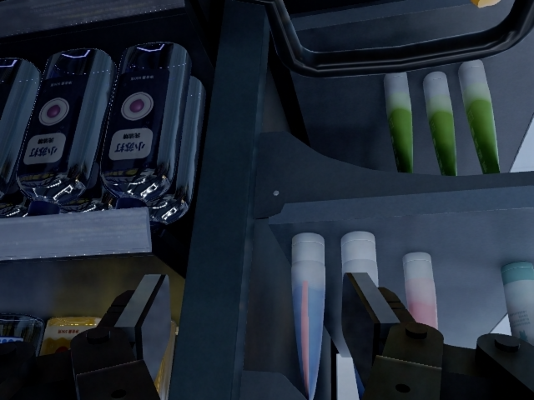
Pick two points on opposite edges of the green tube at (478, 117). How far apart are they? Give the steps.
Actual size ≈ 3.0 cm
Edge pixels: (468, 120), (492, 115)
Size in pixels = √((492 - 468)² + (120 - 115)²) = 25 px
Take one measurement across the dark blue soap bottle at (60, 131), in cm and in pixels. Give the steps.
Actual size ≈ 8.6 cm
Edge pixels: (29, 123), (100, 142)
Size in pixels = √((100 - 29)² + (142 - 123)²) = 73 px
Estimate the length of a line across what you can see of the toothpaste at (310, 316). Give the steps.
Actual size ≈ 2.8 cm
Edge pixels: (293, 316), (323, 316)
Size in pixels = 323 - 293 = 30 px
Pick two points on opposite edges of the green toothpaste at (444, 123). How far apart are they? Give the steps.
Actual size ≈ 3.0 cm
Edge pixels: (429, 125), (453, 122)
Size in pixels = √((453 - 429)² + (125 - 122)²) = 24 px
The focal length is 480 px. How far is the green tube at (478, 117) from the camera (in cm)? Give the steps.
Depth = focal length · actual size / size in pixels = 480 · 3.0 / 25 = 57.6 cm
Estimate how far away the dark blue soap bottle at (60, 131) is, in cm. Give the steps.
Depth = focal length · actual size / size in pixels = 480 · 8.6 / 73 = 56.5 cm
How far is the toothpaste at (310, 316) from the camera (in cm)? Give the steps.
Depth = focal length · actual size / size in pixels = 480 · 2.8 / 30 = 44.8 cm
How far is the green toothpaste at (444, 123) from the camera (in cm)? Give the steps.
Depth = focal length · actual size / size in pixels = 480 · 3.0 / 24 = 60.0 cm
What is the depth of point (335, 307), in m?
0.758
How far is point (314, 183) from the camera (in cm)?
48.4
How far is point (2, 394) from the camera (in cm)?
9.3
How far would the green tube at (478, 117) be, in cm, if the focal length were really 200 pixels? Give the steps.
Depth = focal length · actual size / size in pixels = 200 · 3.0 / 25 = 24.0 cm
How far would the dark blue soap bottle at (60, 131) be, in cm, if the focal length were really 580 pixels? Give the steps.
Depth = focal length · actual size / size in pixels = 580 · 8.6 / 73 = 68.3 cm
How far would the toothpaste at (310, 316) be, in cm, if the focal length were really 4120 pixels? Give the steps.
Depth = focal length · actual size / size in pixels = 4120 · 2.8 / 30 = 384.5 cm
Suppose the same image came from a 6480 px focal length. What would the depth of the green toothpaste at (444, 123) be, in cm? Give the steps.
Depth = focal length · actual size / size in pixels = 6480 · 3.0 / 24 = 810.0 cm
